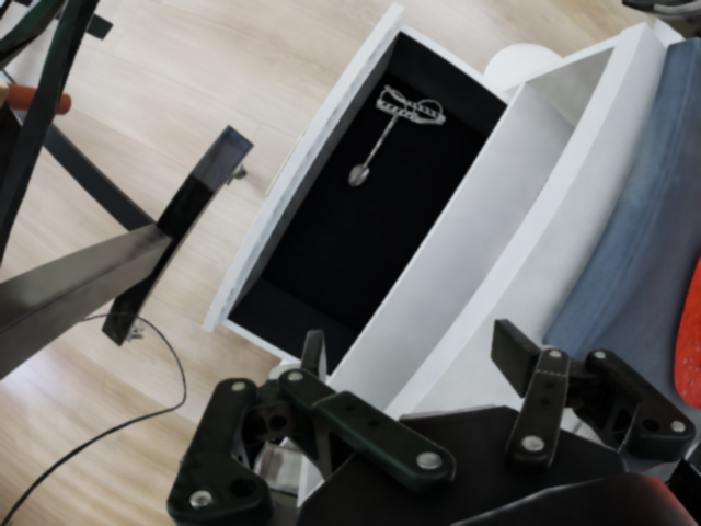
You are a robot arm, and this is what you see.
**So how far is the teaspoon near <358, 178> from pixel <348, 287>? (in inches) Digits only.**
8.3

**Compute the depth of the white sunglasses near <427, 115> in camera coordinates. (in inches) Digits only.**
22.9

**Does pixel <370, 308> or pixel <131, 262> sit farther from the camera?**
pixel <370, 308>

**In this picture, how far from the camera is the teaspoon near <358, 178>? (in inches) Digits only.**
24.2

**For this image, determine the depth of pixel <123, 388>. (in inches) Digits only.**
36.2

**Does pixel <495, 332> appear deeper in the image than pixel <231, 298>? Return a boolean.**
false

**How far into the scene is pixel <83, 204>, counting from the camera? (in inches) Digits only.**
30.3

